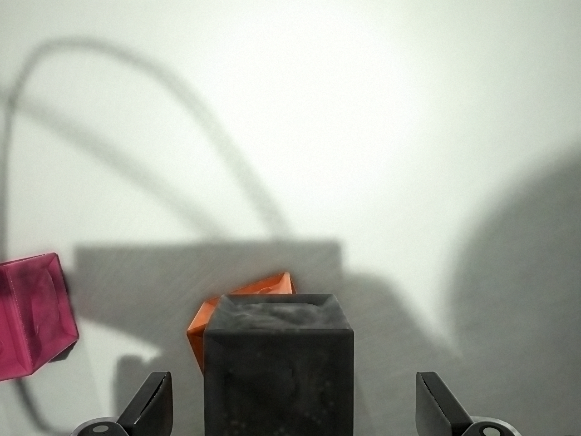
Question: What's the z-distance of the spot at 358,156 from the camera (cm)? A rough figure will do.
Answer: 27 centimeters

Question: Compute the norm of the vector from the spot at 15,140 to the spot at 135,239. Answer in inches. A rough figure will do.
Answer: 3 inches

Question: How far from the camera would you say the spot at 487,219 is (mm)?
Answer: 272 millimeters

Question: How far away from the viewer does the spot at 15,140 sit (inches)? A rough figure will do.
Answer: 10 inches

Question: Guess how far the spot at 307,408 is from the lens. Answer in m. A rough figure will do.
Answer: 0.17 meters

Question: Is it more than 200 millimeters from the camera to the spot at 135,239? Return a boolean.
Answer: true

